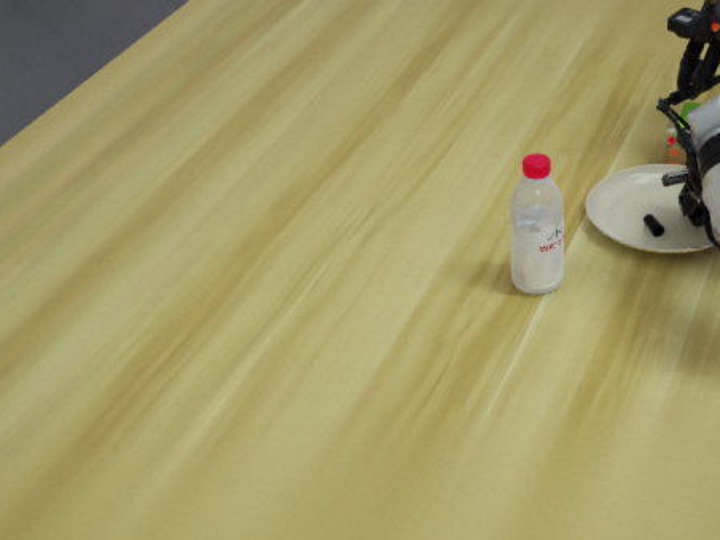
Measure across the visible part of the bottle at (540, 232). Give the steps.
Actual size ≈ 5.9 cm
Endpoints: (511, 232), (563, 232)
Apparent size = 563 - 511 = 52 px
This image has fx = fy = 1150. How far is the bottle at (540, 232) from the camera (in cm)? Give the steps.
Depth = focal length × actual size / apparent size = 1150 × 5.9 / 52 = 130.5 cm
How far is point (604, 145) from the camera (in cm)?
161.0
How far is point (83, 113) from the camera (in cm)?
187.7
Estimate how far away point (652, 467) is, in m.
1.125
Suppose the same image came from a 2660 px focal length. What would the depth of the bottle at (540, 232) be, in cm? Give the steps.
Depth = focal length × actual size / apparent size = 2660 × 5.9 / 52 = 301.8 cm
